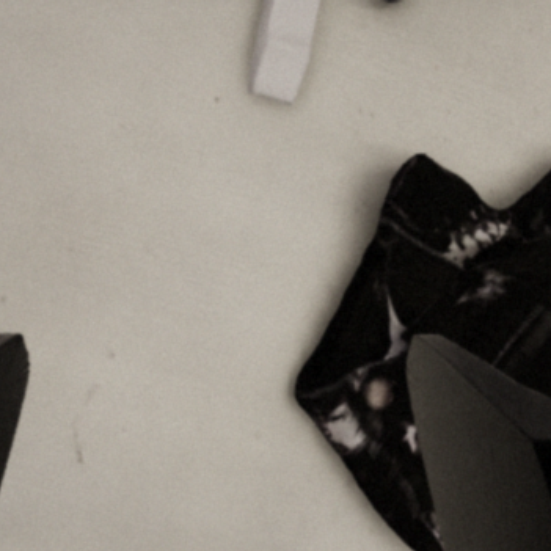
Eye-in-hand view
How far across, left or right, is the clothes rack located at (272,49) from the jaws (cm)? Looks like 2.1 cm right.
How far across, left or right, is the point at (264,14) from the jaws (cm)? Looks like 1.7 cm right.
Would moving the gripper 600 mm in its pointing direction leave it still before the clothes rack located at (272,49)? Nope
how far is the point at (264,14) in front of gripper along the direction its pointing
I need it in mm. 275 mm forward.
